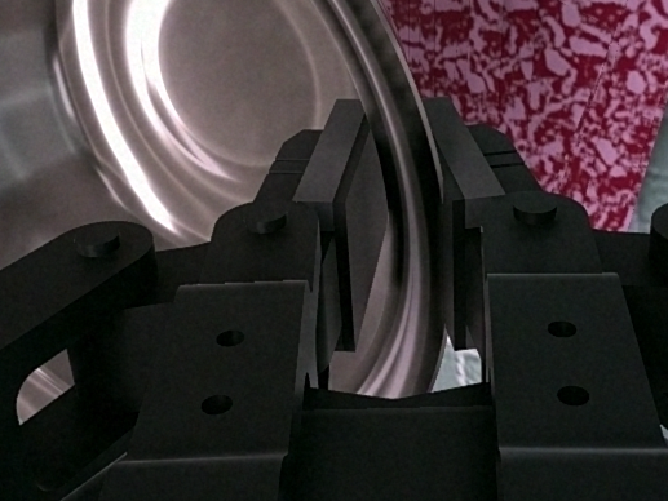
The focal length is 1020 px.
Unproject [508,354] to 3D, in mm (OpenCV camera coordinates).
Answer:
(14, 9, 84)

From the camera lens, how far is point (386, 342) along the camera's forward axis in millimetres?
148

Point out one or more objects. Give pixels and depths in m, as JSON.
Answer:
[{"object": "pink spread cards", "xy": [598, 91], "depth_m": 0.225}]

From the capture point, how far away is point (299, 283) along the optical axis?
96mm

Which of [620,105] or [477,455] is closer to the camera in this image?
[477,455]

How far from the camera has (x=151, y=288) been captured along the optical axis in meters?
0.116

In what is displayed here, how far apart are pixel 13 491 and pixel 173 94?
0.115 meters

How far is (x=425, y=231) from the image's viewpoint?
0.133 metres

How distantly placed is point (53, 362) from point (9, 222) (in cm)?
3.1

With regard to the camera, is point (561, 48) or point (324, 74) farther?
point (561, 48)

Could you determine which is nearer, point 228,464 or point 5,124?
point 228,464

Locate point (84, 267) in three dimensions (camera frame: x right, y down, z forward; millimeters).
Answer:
(-27, 2, 111)

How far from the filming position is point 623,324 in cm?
8.6

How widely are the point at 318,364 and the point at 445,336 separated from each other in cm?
2.3

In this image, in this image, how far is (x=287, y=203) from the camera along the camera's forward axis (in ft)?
0.396

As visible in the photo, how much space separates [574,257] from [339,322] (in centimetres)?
3.5

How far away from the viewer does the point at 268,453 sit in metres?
0.075

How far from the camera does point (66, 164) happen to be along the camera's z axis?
0.216 meters
